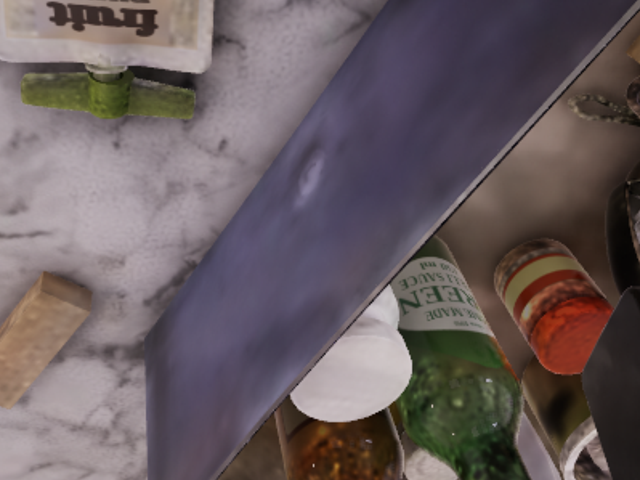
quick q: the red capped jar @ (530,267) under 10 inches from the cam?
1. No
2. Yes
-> 1. No
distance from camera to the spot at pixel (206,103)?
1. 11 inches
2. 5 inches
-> 1. 11 inches
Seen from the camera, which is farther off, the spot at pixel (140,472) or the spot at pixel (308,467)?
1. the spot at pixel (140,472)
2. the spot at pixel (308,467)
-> 1. the spot at pixel (140,472)
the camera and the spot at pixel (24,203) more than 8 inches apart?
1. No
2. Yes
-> 2. Yes
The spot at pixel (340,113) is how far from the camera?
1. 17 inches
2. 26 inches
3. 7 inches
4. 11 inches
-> 4. 11 inches
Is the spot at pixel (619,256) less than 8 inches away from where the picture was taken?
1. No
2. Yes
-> 1. No
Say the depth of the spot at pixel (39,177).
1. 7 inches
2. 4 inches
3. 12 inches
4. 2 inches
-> 3. 12 inches
